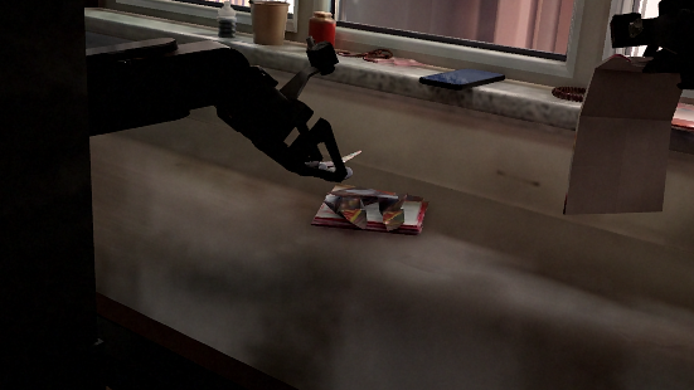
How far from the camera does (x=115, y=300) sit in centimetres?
79.6

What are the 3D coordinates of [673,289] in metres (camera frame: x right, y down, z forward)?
(0.391, 0.114, 0.896)

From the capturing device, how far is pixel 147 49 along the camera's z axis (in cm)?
74.8

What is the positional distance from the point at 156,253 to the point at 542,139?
0.577 metres

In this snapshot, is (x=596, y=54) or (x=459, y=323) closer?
(x=459, y=323)

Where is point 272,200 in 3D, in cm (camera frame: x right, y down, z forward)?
(-10.8, 0.8, 111.7)

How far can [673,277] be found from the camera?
93.2cm

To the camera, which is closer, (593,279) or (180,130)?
(593,279)

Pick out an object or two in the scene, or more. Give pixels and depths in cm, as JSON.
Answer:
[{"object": "folded paper crane", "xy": [345, 206], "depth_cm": 104.3}, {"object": "brown paper cup", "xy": [271, 16], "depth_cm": 140.5}, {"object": "blue phone", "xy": [465, 79], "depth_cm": 115.9}]

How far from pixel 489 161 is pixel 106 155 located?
62.8 cm

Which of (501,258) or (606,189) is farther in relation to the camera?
(501,258)

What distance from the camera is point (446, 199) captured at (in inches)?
46.09

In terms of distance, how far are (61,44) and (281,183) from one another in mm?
833

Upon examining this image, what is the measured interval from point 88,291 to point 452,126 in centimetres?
86.8

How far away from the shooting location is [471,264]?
3.064 feet

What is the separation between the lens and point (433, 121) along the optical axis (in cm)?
123.1

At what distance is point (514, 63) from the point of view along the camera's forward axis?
4.069 feet

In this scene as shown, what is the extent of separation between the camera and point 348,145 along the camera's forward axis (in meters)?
1.349
